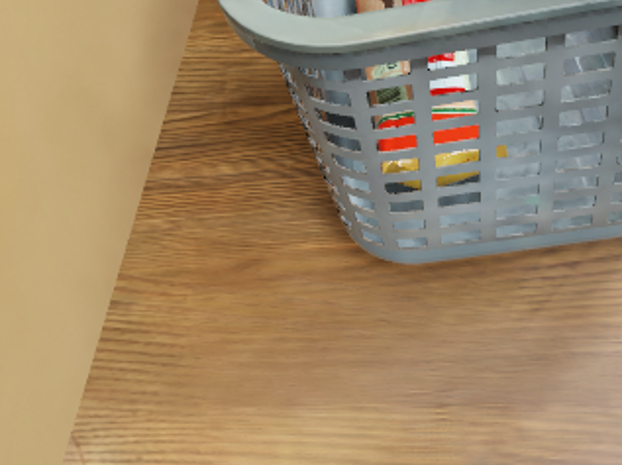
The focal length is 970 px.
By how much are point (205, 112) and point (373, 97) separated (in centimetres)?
16.7

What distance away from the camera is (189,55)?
34.86 inches

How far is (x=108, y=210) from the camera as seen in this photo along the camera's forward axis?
726mm

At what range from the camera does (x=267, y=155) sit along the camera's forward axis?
79.8 cm

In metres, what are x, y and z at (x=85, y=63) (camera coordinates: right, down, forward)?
(-0.160, -0.119, 0.672)

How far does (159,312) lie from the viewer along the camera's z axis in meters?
0.723

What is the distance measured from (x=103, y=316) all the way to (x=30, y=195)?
15.2 centimetres

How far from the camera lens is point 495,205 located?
0.628 m

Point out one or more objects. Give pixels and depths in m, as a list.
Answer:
- grey plastic basket [577,28]: 0.471 m

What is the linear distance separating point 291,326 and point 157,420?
4.44 inches

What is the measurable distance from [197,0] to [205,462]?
465 millimetres

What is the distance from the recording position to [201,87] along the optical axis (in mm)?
858

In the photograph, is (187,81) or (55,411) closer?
(55,411)

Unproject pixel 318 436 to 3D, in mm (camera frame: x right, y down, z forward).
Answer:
(4, 130, 650)

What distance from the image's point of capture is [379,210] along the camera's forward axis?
630 millimetres

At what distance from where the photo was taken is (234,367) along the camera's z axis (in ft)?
2.257
